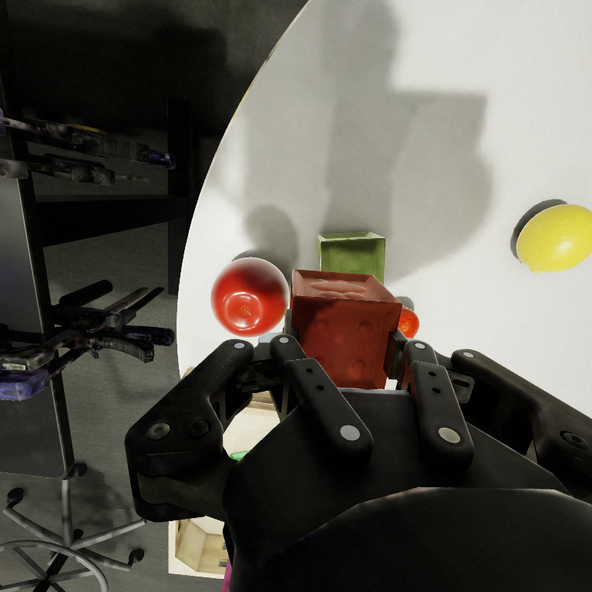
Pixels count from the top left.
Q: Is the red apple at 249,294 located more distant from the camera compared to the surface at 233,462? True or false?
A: true
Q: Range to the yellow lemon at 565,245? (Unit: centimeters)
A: 23.9
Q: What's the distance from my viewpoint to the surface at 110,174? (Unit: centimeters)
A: 32.4
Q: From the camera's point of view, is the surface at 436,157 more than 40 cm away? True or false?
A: false
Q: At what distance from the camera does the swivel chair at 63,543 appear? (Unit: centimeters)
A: 134.9
